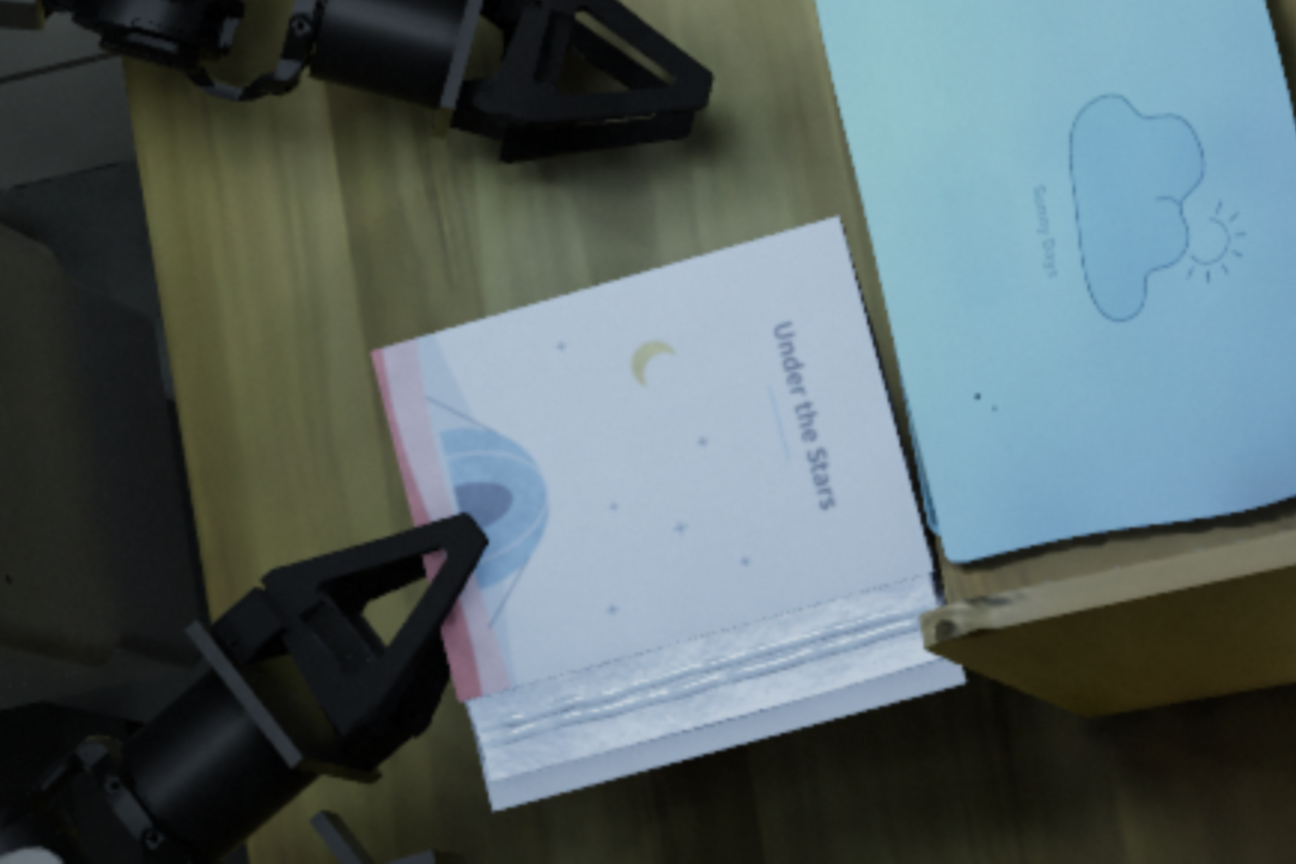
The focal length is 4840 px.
Prompt: For a two-finger grasp, how wide is the white album at pixel (627, 552)? In centimeters, please. Reply in plain English.
Response: It measures about 16 cm.

